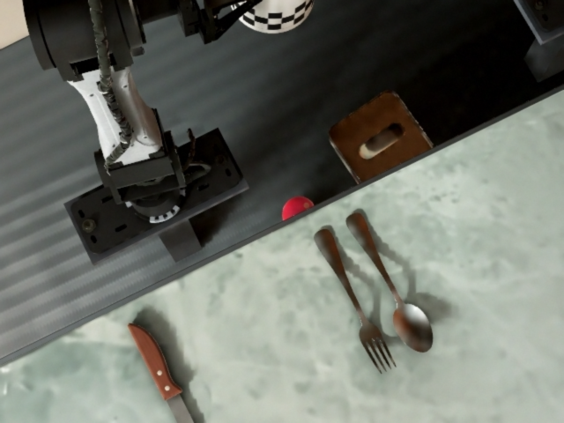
In three-dimensional space, how far apart are the silver spoon located at [416, 326] and the tissue box lid located at [387, 104]? (in cm) Round it.
=> 42 cm
In three-dimensional space, how far apart are the surface at [278, 44] and the brown handled knife located at [156, 371]? (in cm) Round it.
=> 64 cm
In three-dimensional space, how far apart are the surface at [56, 179] and the silver fork located at [332, 256]? (in cm) Round it.
=> 55 cm
In three-dimensional space, how far apart are the surface at [142, 134] and the surface at [156, 160]? (in cm) Round it.
=> 5 cm
In three-dimensional space, how far apart are the surface at [222, 91] and the surface at [119, 198]? (in cm) Round it.
=> 50 cm
Would you say the surface at [119, 198] sits under 260 cm away from the camera?
=> yes
Estimate how far from the lens the silver fork located at [332, 256] is. (in cm) Round it.
=> 128 cm
